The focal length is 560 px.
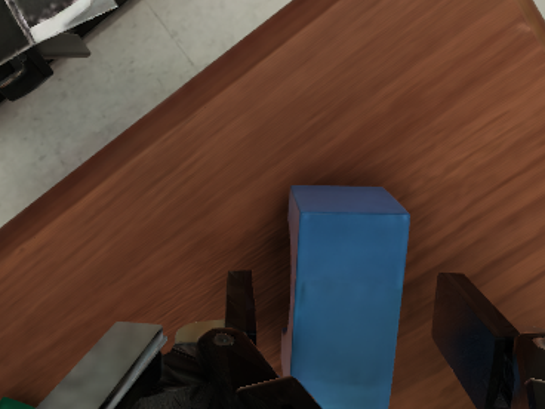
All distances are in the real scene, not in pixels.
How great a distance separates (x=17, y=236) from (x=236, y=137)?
7.8 centimetres

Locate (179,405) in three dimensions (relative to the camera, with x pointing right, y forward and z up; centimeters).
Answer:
(-1.9, 11.1, -4.0)

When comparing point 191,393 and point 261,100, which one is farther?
point 261,100

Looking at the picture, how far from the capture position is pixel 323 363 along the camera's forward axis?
15.8 cm

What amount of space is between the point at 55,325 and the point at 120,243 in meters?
0.037

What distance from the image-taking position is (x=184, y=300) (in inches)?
7.18

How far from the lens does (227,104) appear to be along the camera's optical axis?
166 millimetres

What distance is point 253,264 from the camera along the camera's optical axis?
180mm

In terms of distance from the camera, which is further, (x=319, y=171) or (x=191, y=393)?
(x=319, y=171)

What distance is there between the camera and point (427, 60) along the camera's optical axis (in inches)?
6.53

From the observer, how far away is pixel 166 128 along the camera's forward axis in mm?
167

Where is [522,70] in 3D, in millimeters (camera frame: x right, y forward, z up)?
(73, 169, 40)

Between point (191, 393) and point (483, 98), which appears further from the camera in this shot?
point (483, 98)

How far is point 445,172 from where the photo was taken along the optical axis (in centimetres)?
17.6

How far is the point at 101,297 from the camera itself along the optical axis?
0.180 metres

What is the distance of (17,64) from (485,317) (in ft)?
0.696

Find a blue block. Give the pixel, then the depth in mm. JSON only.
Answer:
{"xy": [325, 317], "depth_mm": 154}

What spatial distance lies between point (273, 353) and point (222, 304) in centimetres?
2.5
